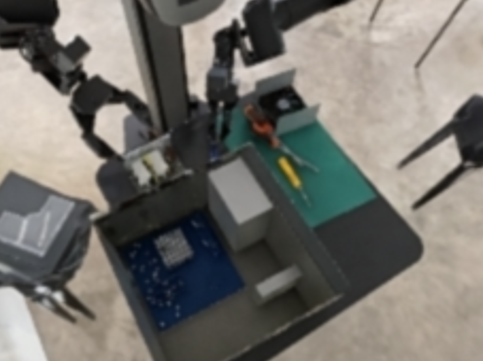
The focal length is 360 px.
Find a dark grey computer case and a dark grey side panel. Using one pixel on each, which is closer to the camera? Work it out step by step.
Dark grey computer case: pixel (213, 234), depth ~ 97.1 cm
Dark grey side panel: pixel (32, 232), depth ~ 130.4 cm
Comparison: 97.1 < 130.4
Closer to the camera: dark grey computer case
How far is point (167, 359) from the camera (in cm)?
85.7
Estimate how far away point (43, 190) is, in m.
1.377
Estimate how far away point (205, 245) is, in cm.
96.0
